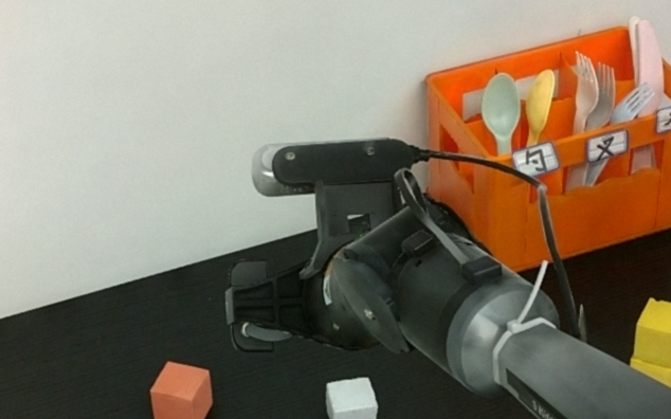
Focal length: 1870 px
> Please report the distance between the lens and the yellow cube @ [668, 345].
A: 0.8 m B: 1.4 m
B
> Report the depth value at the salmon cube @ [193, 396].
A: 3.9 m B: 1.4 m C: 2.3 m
B
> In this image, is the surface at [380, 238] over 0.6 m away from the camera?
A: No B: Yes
B
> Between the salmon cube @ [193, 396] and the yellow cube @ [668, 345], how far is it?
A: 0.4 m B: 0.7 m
A
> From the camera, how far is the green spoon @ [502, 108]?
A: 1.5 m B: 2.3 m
A
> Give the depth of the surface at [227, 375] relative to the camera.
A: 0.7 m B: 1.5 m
B
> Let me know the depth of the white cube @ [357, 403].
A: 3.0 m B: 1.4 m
B
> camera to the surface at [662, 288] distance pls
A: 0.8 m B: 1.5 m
B
